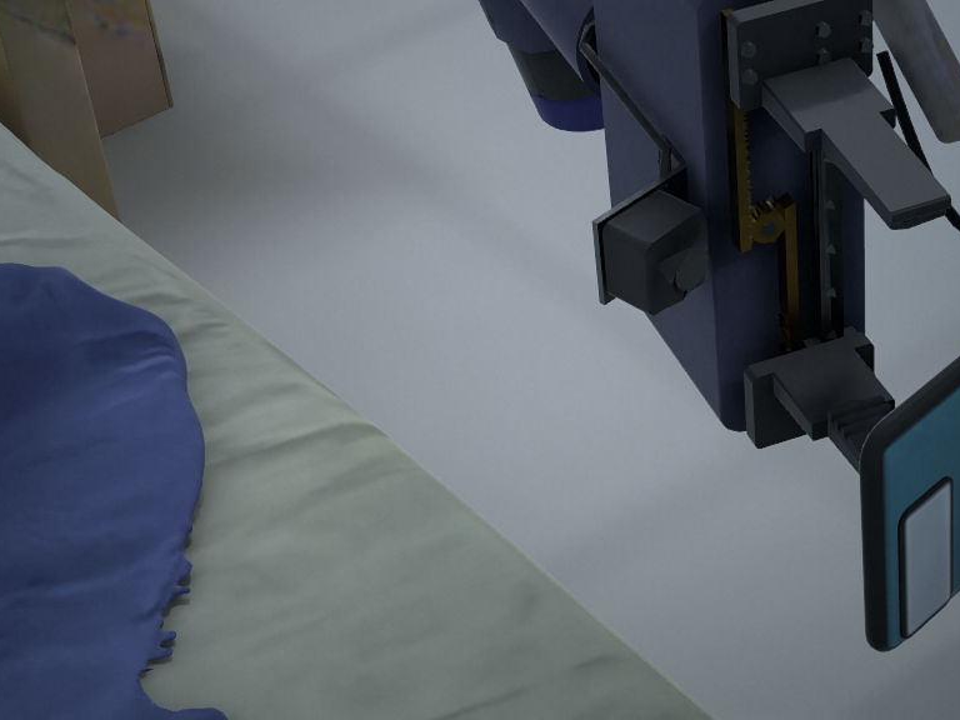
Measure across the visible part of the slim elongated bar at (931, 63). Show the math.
Physical size ≈ 1.9 cm
Edge pixels: (905, 78), (953, 52)
Size in pixels = √((953 - 905)² + (78 - 52)²) = 55 px
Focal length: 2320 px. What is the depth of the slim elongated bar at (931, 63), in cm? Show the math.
Depth = focal length × physical size / size in pixels = 2320 × 1.9 / 55 = 80.1 cm
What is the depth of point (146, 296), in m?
1.31
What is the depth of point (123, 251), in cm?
135.0
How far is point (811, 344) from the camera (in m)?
0.66
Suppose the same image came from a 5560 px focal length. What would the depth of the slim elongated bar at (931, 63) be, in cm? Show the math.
Depth = focal length × physical size / size in pixels = 5560 × 1.9 / 55 = 192.1 cm
